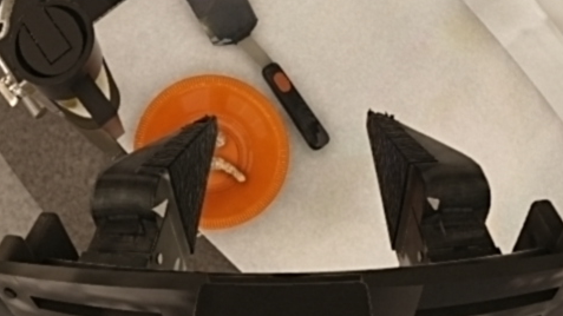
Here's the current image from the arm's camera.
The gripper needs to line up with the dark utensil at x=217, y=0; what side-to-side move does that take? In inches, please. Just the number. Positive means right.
-3.9
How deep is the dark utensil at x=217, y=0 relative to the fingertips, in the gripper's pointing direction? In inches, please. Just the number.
13.8
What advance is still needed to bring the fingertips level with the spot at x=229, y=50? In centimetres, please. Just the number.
32.6
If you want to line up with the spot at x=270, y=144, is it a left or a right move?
left
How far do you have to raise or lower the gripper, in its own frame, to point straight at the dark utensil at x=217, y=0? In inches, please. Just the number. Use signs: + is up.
-1.7
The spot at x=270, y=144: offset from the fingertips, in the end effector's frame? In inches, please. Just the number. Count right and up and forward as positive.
(-1.1, -6.9, 9.0)
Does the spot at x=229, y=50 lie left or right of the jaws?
left
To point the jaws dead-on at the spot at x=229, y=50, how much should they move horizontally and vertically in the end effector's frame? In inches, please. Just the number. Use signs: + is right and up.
(-3.3, -3.9)
